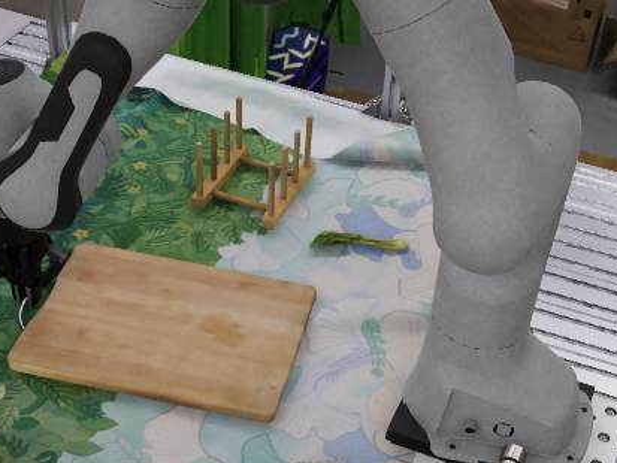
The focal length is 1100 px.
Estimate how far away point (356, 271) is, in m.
1.538
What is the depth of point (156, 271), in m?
1.483
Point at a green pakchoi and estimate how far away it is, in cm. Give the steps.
Location: (327, 238)
Edges: (315, 238), (409, 242)
Span in pixels = √((409 - 315)² + (242 - 238)²) = 94 px
Actual span ≈ 13.5 cm
Depth = focal length × actual span / span in pixels = 1100 × 13.5 / 94 = 158.0 cm
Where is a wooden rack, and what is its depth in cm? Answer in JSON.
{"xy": [299, 173], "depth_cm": 167.2}
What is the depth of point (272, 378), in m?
1.350
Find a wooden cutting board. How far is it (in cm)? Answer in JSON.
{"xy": [212, 315], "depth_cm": 142.6}
